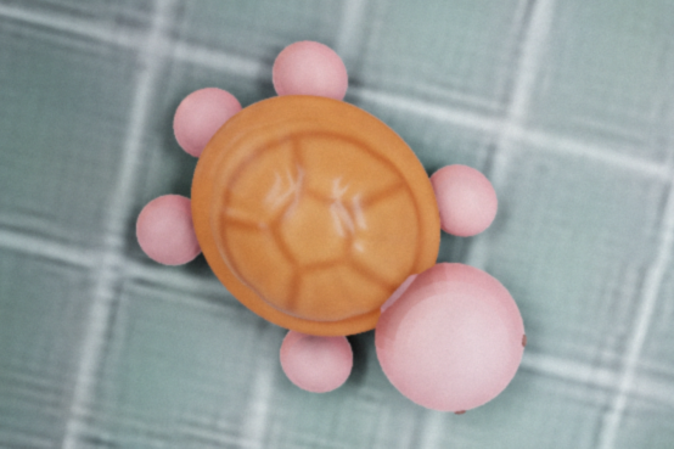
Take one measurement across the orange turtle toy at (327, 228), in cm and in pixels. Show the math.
Actual size ~ 8.5 cm
Endpoints: (179, 105), (510, 380)
Size in the image = sqrt((510 - 179)**2 + (380 - 105)**2) = 430 px
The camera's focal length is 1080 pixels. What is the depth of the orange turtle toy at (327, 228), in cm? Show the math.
Depth = focal length * actual size / size in the image = 1080 * 8.5 / 430 = 21.3 cm
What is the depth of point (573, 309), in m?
0.236
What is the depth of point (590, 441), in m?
0.240
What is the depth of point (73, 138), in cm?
22.9
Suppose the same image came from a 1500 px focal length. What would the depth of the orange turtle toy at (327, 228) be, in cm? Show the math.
Depth = focal length * actual size / size in the image = 1500 * 8.5 / 430 = 29.7 cm
